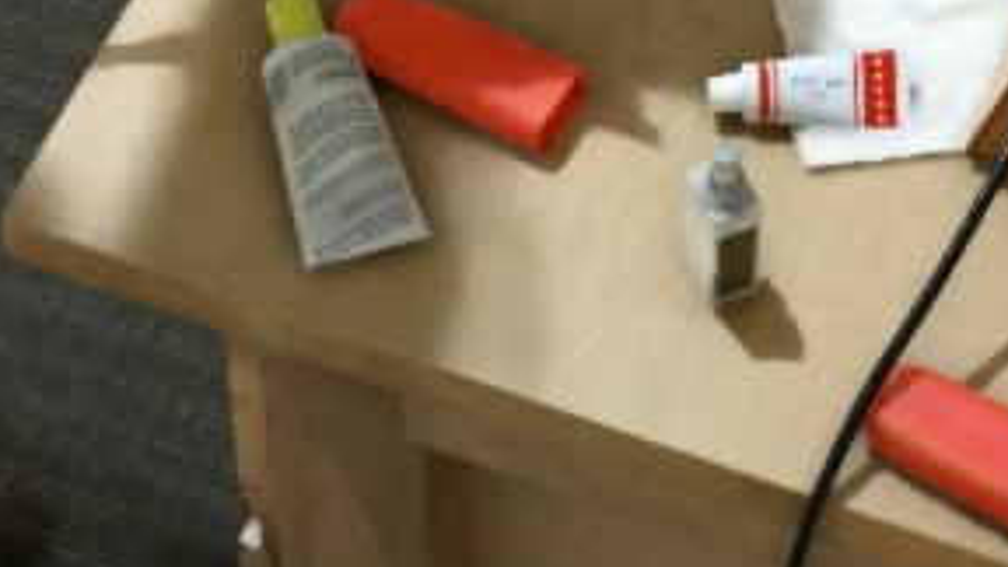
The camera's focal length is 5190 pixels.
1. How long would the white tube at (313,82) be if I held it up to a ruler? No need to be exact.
about 10 centimeters
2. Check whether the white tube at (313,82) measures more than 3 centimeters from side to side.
yes
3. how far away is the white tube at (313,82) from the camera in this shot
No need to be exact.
about 214 centimeters
